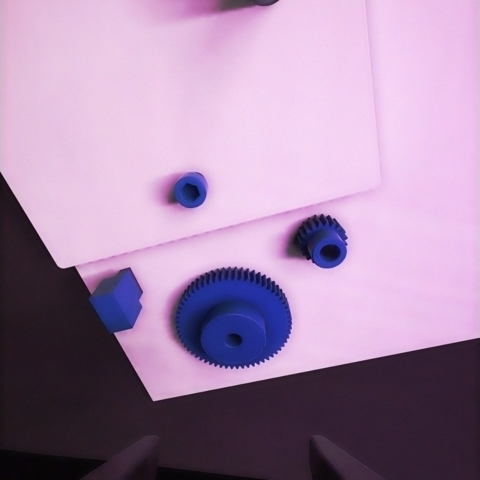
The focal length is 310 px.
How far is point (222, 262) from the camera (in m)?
0.160
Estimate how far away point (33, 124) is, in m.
0.119
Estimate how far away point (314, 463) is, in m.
0.096
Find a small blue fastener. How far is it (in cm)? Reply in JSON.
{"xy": [193, 195], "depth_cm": 12.1}
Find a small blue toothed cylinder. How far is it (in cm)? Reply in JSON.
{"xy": [314, 236], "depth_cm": 13.9}
